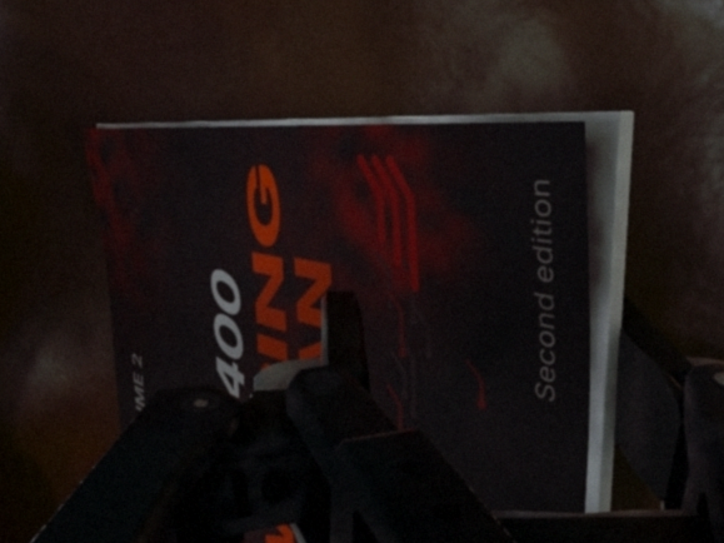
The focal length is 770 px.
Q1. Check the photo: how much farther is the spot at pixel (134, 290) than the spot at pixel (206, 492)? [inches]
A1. 6.8 inches.

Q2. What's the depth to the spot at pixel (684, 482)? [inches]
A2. 5.0 inches.

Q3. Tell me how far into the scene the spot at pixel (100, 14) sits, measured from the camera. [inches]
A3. 11.1 inches.

